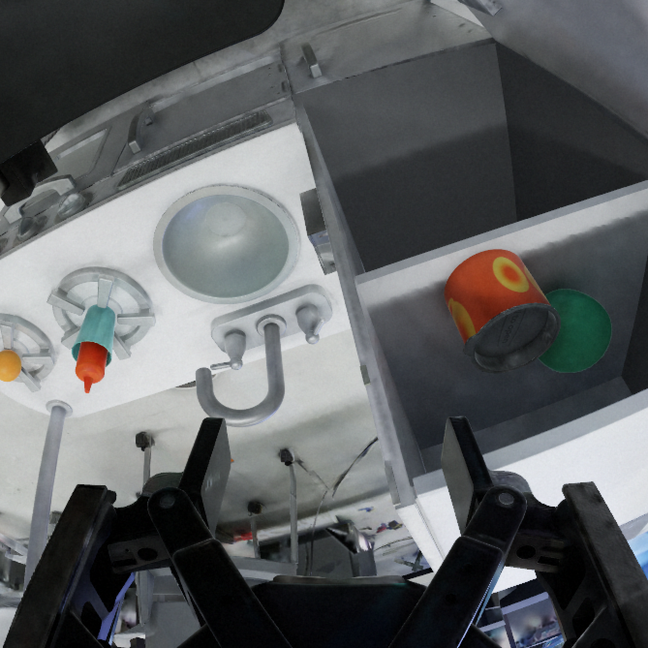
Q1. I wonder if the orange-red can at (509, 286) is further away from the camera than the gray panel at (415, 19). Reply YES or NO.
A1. NO

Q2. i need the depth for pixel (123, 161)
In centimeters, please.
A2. 56.8 centimeters from the camera.

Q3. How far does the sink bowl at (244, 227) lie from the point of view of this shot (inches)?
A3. About 23.8 inches.

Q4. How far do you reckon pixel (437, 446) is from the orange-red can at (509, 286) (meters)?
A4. My estimate is 0.256 meters.

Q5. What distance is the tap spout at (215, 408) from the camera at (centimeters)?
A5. Roughly 51.3 centimeters from the viewpoint.

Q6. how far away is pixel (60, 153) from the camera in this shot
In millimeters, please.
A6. About 740 millimeters.

